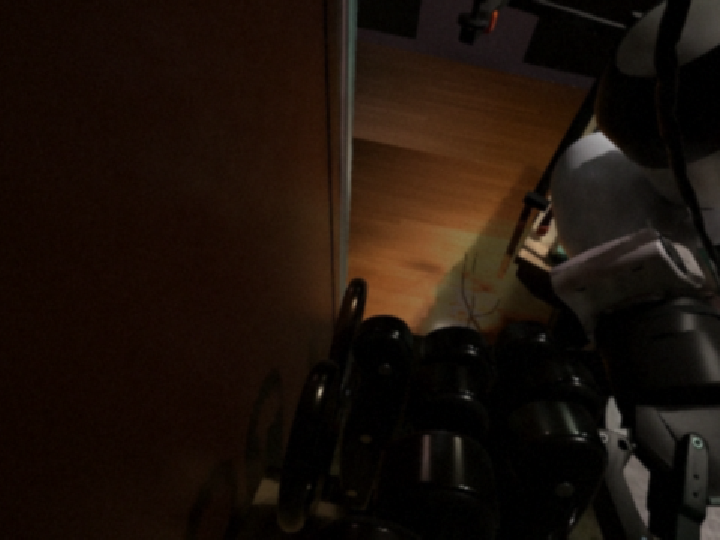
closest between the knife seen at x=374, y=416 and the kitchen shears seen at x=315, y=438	The kitchen shears.
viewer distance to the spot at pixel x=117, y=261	0.08 metres.
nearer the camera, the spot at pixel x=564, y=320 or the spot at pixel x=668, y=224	The spot at pixel x=668, y=224.
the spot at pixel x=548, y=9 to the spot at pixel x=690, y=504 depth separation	0.44 metres.
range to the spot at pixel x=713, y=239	0.24 metres.
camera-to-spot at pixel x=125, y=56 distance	0.07 metres.
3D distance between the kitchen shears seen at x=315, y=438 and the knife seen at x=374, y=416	0.05 metres.
